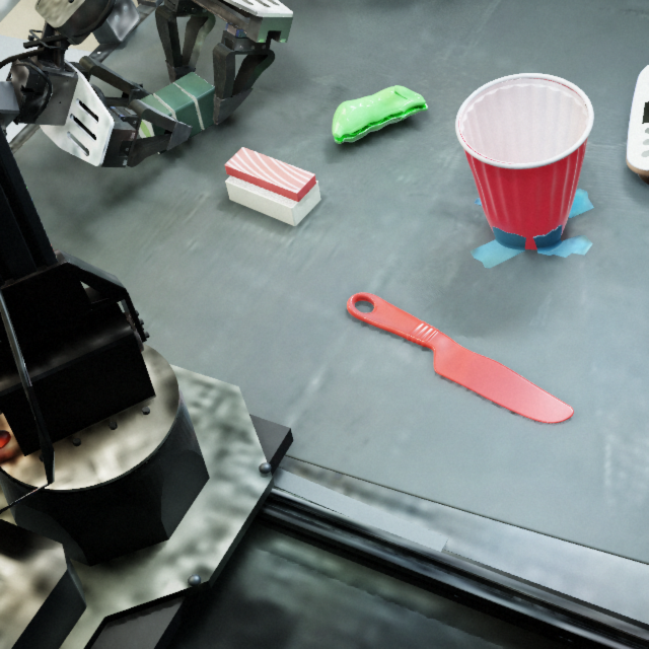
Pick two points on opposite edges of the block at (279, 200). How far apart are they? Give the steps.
True span ≈ 7.5 cm
Edge pixels: (230, 198), (316, 203)
Apparent span = √((316 − 230)² + (203 − 198)²) = 86 px
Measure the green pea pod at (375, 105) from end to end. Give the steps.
True span ≈ 7.7 cm
Edge pixels: (332, 123), (413, 91)
Apparent span = √((413 − 332)² + (123 − 91)²) = 87 px
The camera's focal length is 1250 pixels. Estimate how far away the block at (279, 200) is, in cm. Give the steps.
Distance = focal length × true span / apparent span = 1250 × 7.5 / 86 = 109.0 cm
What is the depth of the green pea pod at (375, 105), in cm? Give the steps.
Distance = focal length × true span / apparent span = 1250 × 7.7 / 87 = 110.6 cm
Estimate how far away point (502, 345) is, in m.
0.923
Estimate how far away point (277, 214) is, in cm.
103.6
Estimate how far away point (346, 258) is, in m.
1.003
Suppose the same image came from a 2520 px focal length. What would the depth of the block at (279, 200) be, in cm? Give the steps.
Distance = focal length × true span / apparent span = 2520 × 7.5 / 86 = 219.8 cm
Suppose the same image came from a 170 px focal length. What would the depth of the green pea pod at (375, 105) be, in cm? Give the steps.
Distance = focal length × true span / apparent span = 170 × 7.7 / 87 = 15.0 cm
